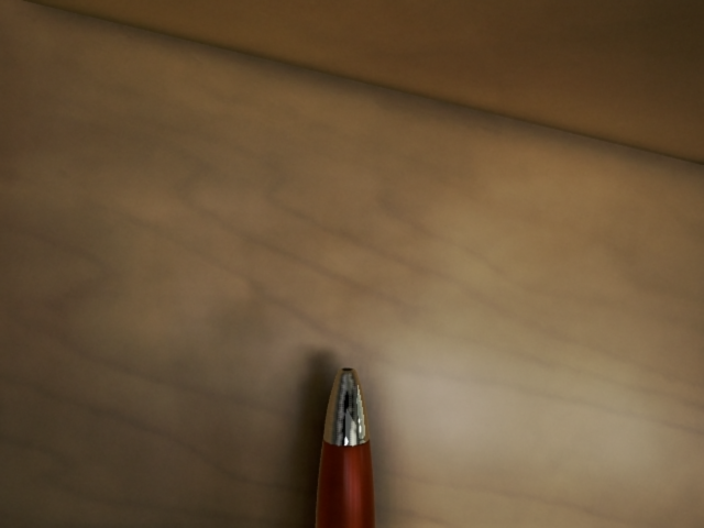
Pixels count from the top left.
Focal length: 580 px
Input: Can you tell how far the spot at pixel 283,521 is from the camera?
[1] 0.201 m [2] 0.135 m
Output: [2]
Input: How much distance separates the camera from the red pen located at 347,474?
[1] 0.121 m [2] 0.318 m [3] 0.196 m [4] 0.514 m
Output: [1]
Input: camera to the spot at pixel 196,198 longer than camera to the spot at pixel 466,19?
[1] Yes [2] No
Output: [1]
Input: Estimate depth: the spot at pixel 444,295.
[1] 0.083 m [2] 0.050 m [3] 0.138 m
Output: [3]
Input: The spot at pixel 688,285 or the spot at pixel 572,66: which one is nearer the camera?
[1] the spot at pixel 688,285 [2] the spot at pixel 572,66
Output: [2]
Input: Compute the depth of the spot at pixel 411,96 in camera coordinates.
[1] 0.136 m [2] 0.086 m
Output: [1]
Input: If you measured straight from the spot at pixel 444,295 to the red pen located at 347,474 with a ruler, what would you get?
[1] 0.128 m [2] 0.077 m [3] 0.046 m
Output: [3]
